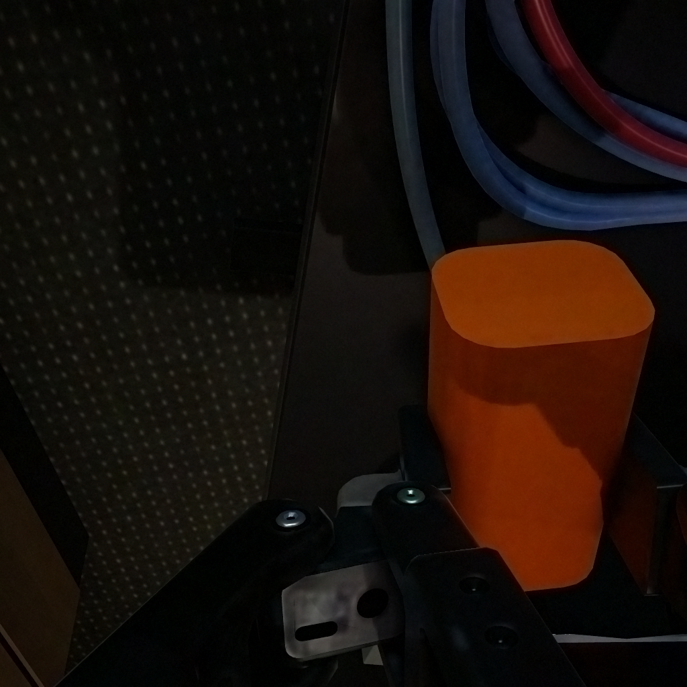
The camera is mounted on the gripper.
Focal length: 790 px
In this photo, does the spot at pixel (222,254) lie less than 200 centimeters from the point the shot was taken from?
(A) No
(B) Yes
B
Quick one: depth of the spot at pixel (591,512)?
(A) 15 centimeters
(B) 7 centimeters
A
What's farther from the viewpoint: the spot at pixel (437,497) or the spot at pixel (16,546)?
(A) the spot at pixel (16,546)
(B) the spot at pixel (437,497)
A
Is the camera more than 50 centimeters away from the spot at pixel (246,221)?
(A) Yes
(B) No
A
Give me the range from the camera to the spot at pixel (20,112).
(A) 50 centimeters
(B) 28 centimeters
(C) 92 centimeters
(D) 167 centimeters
C
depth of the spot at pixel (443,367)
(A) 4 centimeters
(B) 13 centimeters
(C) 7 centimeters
B
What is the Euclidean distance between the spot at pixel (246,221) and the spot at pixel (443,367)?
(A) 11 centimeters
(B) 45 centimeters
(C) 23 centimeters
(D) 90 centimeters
D
